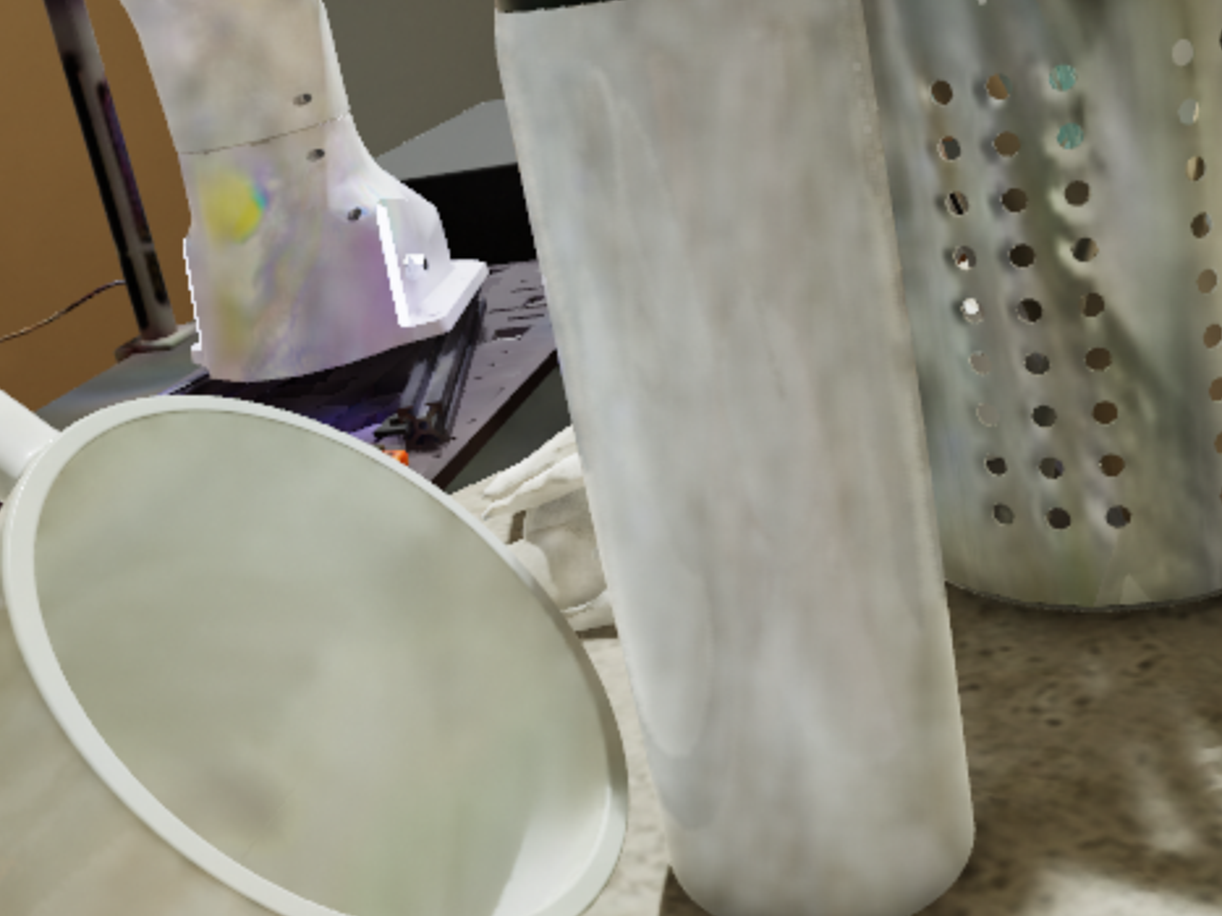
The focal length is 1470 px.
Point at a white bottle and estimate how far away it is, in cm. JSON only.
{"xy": [637, 27], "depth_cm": 25.5}
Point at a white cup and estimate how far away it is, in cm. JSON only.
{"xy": [317, 878], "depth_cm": 25.4}
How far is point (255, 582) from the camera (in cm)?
24.4
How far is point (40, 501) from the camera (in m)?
0.182
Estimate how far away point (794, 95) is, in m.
0.260
